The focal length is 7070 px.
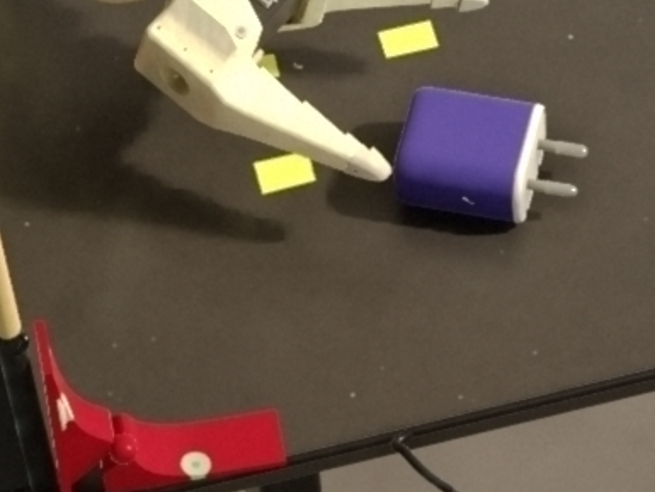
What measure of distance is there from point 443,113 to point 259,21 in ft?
0.263

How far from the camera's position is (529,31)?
2683mm

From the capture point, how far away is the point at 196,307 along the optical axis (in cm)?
261.9

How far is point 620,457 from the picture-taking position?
11.285 ft

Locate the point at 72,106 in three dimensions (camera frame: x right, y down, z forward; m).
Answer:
(-0.097, -0.053, 2.674)

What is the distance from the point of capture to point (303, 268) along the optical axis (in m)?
2.626

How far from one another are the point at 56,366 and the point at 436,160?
6.28 inches

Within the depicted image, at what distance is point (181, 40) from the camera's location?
2.592 m

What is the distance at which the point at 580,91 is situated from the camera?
266.6cm

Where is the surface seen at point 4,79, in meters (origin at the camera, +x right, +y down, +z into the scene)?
(-0.123, -0.063, 2.683)

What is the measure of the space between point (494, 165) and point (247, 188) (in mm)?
99

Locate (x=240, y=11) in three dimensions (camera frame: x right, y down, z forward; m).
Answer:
(-0.032, -0.086, 2.592)

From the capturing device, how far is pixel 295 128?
2.594 m

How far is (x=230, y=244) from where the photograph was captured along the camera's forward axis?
2634 millimetres

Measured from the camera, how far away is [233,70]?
2592 millimetres

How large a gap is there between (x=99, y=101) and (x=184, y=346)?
0.386 feet
